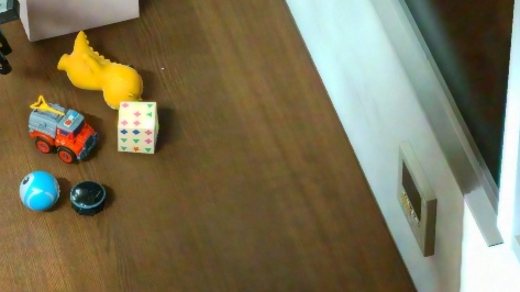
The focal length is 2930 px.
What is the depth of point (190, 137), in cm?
455.0
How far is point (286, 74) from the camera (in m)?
4.640
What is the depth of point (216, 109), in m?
4.591
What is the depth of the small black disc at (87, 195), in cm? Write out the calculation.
Physical span ≈ 5.4 cm
Opposite edges: (87, 181), (87, 216)
Apparent span = 216 - 181 = 35 px
Depth = focal length × physical span / apparent span = 2930 × 5.4 / 35 = 452.1 cm
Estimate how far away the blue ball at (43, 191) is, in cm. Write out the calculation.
Physical span ≈ 5.9 cm
Opposite edges: (19, 191), (59, 191)
Apparent span = 59 - 19 = 40 px
Depth = focal length × physical span / apparent span = 2930 × 5.9 / 40 = 432.2 cm
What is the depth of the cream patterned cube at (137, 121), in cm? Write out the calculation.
Physical span ≈ 7.8 cm
Opposite edges: (137, 102), (137, 152)
Apparent span = 152 - 102 = 50 px
Depth = focal length × physical span / apparent span = 2930 × 7.8 / 50 = 457.1 cm
